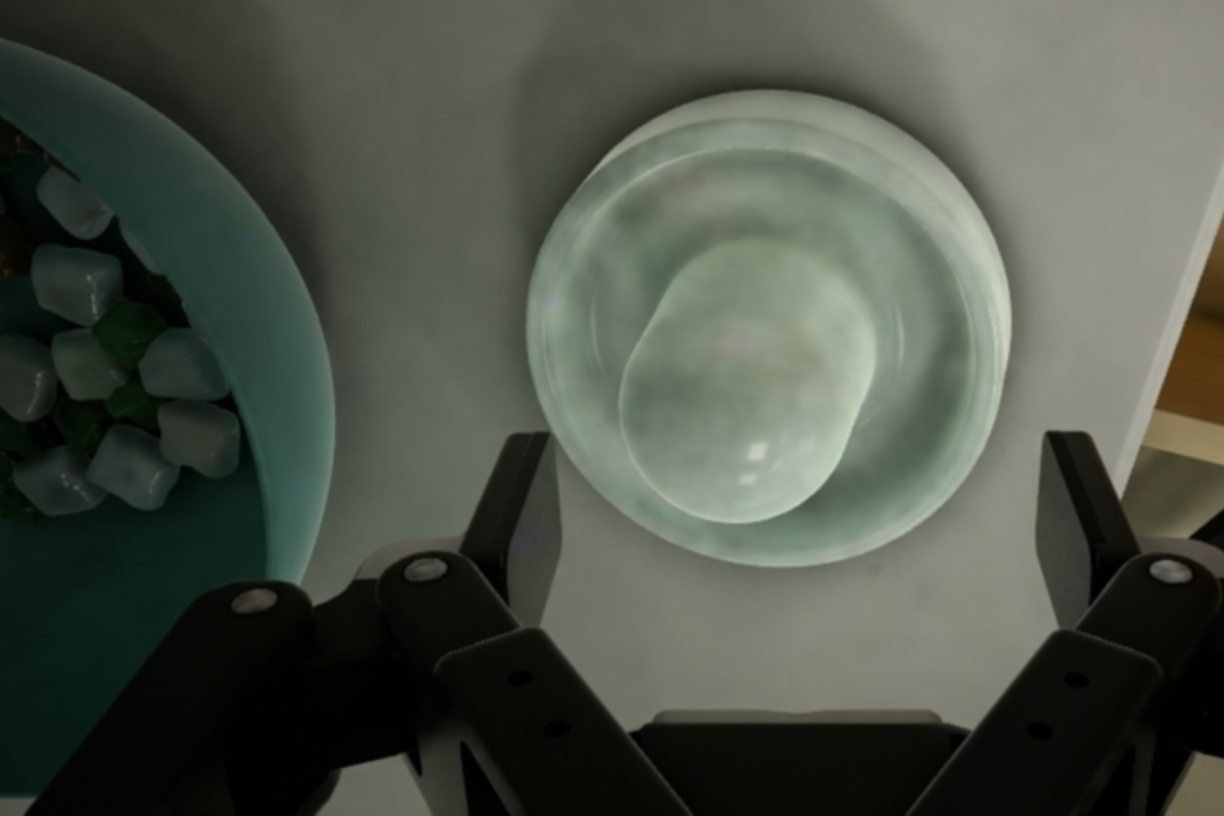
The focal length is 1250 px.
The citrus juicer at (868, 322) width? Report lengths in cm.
Width-wise, the citrus juicer at (868, 322) comes in at 9.7 cm.
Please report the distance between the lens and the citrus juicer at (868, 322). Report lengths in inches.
The citrus juicer at (868, 322) is at a depth of 10.0 in.
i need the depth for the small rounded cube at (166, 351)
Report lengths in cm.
In camera coordinates, the small rounded cube at (166, 351) has a depth of 28.6 cm.
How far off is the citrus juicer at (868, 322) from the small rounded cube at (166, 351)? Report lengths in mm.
The distance from the small rounded cube at (166, 351) to the citrus juicer at (868, 322) is 162 mm.
